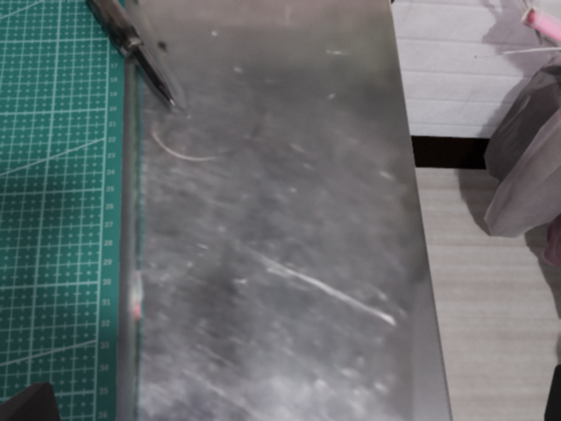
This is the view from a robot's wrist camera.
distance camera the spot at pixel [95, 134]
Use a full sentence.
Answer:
Judging by eye, the spot at pixel [95, 134] is 337 millimeters from the camera.
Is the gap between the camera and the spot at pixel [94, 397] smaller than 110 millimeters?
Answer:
No
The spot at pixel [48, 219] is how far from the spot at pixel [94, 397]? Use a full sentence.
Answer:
The 3D distance between the spot at pixel [94, 397] and the spot at pixel [48, 219] comes to 95 millimeters.
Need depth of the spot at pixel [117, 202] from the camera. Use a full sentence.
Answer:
The camera sees the spot at pixel [117, 202] at a depth of 318 millimeters.
